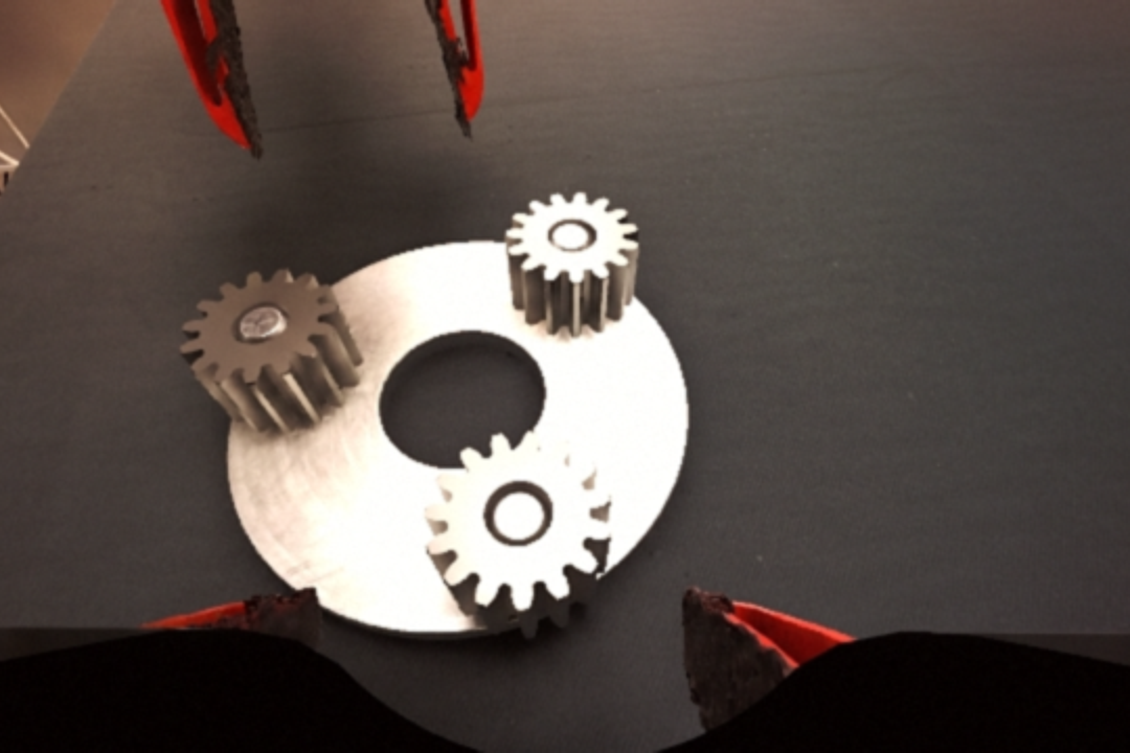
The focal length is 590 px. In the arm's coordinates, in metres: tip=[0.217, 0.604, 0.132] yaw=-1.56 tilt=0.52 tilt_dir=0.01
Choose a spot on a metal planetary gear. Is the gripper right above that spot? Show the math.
Metal planetary gear: pixel (530, 572)
Going straight down, the gripper lands at: (523, 708)
Error right in the picture ≈ 0.002 m
Error up in the picture ≈ 0.022 m
Picture right, in the arm's axes = (cos(yaw), sin(yaw)) = (cos(-1.56), sin(-1.56)) = (0.011, -1.000)
Picture up, in the arm's axes = (-sin(yaw), cos(yaw)) = (1.000, 0.011)
Move = error right * picture right + error up * picture up = 0.002 * (0.011, -1.000) + 0.022 * (1.000, 0.011) = (0.022, -0.002) m
New position = tip + move = (0.217, 0.604) + (0.022, -0.002) = (0.239, 0.602) m
Distance to move = sqrt(0.022^2 + (-0.002)^2) = 0.022 m
Lined up (within 0.02 m)? 0.022 >= 0.02, so no
